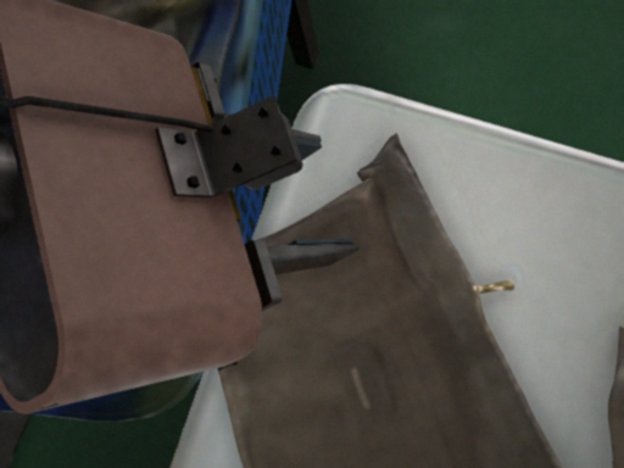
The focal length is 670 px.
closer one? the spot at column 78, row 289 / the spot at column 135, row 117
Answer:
the spot at column 78, row 289
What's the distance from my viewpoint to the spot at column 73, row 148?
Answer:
22 cm
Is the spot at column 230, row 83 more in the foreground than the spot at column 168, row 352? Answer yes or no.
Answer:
no
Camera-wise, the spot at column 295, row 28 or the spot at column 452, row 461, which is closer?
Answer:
the spot at column 452, row 461
